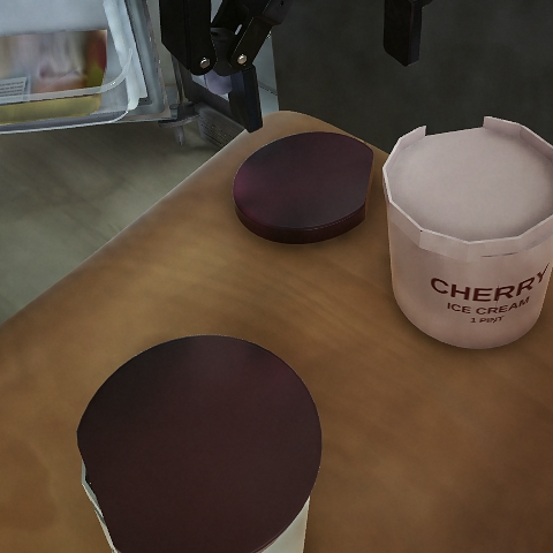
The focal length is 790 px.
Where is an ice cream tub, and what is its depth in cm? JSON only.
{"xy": [499, 214], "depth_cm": 38.4}
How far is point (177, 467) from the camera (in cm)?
29.2
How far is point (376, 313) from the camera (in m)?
0.459
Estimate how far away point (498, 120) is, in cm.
41.1
